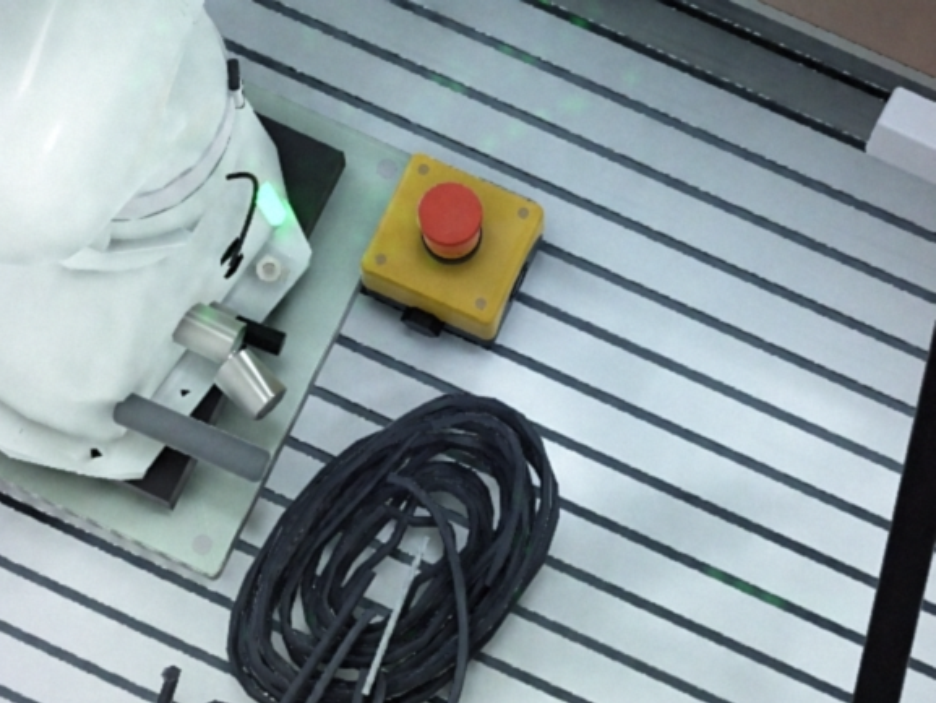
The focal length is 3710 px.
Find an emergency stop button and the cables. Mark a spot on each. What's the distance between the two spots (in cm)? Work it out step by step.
Emergency stop button: at (466, 268), depth ≈ 188.1 cm
Cables: at (446, 534), depth ≈ 186.3 cm
Difference across the image ≈ 13.5 cm
Depth difference = 188.1 − 186.3 = 1.8 cm
Distance = √(difference across the image² + depth difference²) = √(13.5² + 1.8²) = 13.6 cm
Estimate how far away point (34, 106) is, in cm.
152.7
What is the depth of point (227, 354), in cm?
184.2
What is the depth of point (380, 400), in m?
1.925
